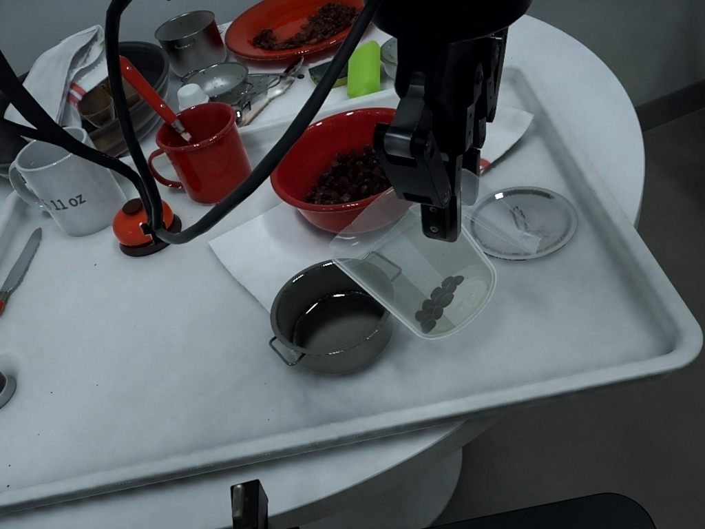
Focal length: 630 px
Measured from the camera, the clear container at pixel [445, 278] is 0.382 m away.
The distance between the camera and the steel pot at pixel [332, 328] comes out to 0.532 m.
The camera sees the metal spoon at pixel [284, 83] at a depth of 0.876 m.
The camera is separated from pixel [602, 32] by 1.513 m.
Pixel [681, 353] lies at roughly 0.414 m from the camera.
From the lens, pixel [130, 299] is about 0.621 m away.
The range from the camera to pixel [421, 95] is 0.273 m.
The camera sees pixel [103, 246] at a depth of 0.696 m.
